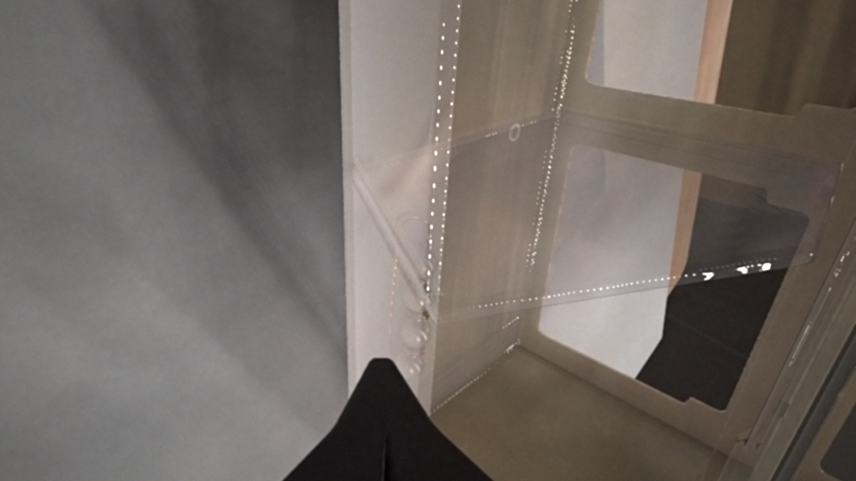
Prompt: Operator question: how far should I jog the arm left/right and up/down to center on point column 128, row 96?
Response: 0.051 metres to the left and 0.054 metres up

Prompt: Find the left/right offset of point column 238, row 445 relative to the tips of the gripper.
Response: 0.047 metres to the left

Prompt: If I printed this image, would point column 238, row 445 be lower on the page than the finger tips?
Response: yes

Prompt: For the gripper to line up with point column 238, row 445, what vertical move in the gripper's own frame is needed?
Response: 0.057 metres down

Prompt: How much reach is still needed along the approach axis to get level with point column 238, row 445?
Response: 0.035 metres

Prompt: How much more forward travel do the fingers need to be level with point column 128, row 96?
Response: 0.029 metres

